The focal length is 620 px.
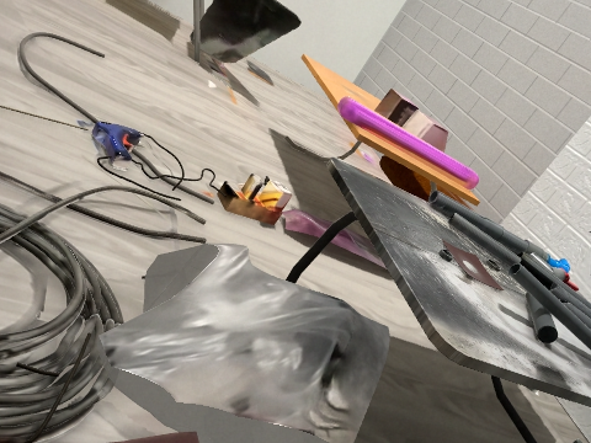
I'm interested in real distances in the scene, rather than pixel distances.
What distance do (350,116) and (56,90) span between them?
23.83 inches

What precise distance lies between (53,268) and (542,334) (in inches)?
25.77

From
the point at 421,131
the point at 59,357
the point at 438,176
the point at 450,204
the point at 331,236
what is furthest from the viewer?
the point at 421,131

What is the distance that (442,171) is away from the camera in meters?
1.449

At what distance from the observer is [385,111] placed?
5.219ft

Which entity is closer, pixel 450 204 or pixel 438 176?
pixel 450 204

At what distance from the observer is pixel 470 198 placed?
1444 millimetres

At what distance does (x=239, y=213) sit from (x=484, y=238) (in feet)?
1.641

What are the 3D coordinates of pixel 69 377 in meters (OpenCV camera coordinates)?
(-0.229, 0.158, 0.647)

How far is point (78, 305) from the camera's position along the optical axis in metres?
0.743

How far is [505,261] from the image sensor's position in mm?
1061

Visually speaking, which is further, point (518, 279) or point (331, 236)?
point (331, 236)

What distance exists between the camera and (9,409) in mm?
597

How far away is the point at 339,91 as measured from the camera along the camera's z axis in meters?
1.608

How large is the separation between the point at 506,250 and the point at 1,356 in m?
0.784

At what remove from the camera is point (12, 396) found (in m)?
0.601

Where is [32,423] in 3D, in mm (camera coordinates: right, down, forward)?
(-247, 190, 601)
